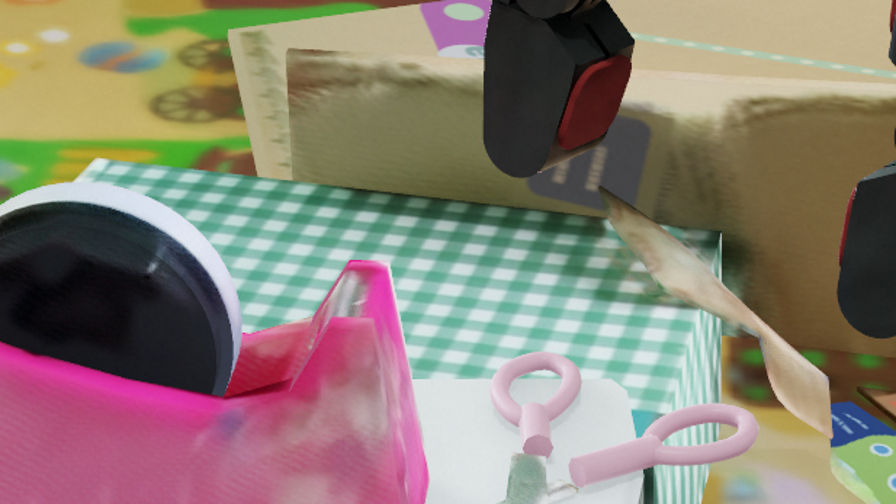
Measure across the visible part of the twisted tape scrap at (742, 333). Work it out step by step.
True size ≈ 14.5 cm
Endpoints: (602, 204), (830, 414)
Size in the image = √((830 - 602)² + (414 - 204)²) = 310 px
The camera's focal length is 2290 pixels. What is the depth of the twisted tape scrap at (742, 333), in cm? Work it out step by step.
Distance = focal length × true size / size in the image = 2290 × 14.5 / 310 = 107.1 cm
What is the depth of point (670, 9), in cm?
165.4
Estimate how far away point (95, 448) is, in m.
0.658
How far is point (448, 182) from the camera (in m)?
1.147
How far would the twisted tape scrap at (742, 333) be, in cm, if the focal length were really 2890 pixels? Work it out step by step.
Distance = focal length × true size / size in the image = 2890 × 14.5 / 310 = 135.2 cm
